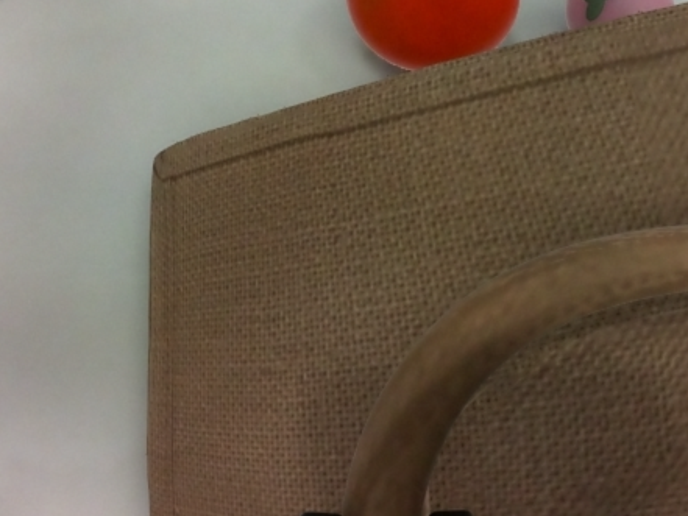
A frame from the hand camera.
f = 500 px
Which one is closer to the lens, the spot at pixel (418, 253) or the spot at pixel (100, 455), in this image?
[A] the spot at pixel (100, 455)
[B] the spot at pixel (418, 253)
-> B
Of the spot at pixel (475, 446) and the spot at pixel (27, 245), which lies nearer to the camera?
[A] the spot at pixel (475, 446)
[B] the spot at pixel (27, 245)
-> A
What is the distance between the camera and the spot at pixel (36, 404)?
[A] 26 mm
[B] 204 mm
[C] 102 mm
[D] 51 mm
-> B
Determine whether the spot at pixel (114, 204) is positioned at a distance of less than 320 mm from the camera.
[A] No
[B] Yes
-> B
